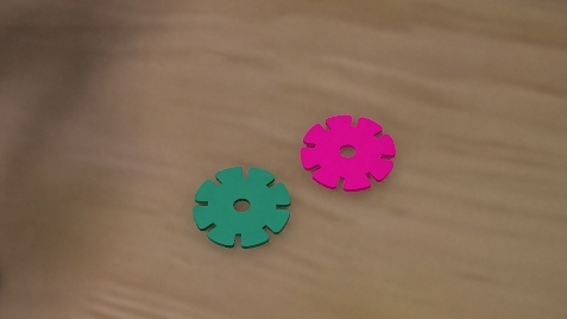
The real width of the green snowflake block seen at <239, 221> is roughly 2.7 centimeters.
